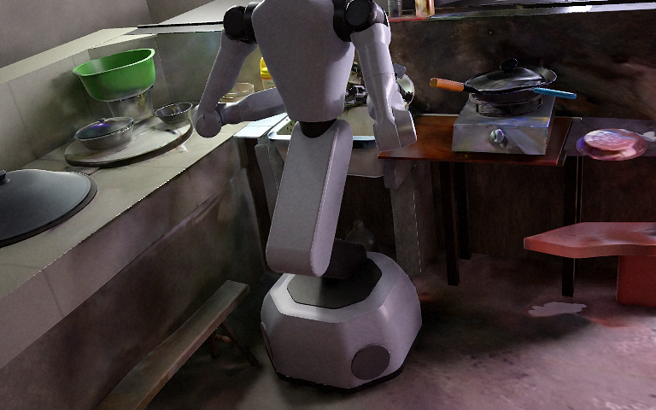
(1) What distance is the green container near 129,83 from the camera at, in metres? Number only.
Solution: 2.71
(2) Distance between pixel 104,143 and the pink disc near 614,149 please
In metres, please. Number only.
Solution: 1.86
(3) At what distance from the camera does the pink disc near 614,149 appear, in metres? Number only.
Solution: 2.02
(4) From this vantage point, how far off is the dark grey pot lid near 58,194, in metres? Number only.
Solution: 2.18
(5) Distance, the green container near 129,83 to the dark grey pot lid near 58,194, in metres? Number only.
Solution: 0.71
